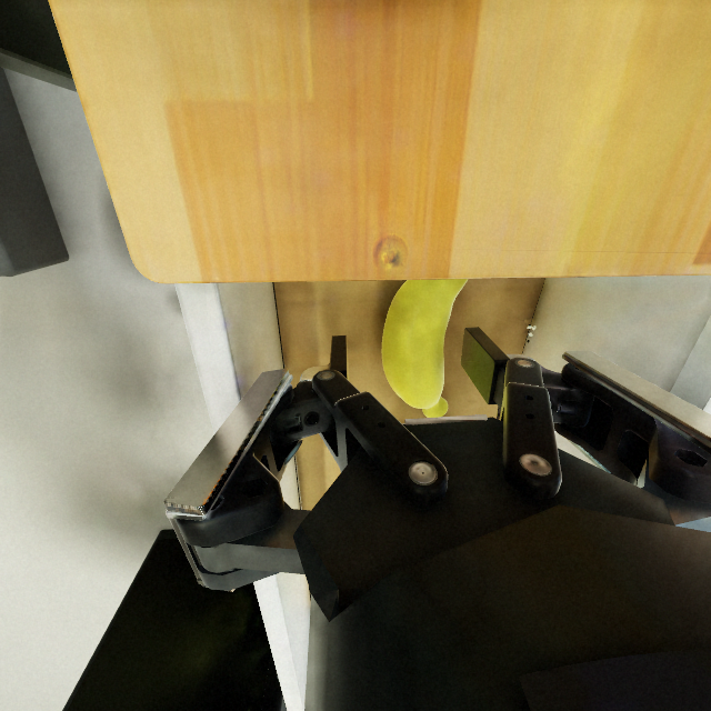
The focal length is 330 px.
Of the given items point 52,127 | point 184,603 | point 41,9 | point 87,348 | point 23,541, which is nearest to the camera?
point 41,9

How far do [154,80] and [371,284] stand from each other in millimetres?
117

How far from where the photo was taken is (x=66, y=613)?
1207 millimetres

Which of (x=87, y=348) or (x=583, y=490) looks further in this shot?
(x=87, y=348)

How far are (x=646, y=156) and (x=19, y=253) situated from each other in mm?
761

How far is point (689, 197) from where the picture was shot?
0.243 ft

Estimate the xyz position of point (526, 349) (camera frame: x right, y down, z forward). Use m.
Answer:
(0.108, -0.004, 0.209)

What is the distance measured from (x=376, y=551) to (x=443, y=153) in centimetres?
8.2

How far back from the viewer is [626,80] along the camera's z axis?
0.064 meters

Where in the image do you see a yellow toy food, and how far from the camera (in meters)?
(403, 371), 0.161 meters

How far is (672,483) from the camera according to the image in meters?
0.078

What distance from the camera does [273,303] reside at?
0.166 metres

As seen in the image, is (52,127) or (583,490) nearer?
(583,490)

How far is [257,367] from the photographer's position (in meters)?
0.134

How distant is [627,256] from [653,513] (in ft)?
0.192

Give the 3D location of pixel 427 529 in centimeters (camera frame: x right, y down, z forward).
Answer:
(1.5, 3.6, 6.8)

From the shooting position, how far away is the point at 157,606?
2.656 feet

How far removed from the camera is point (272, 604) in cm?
17.3
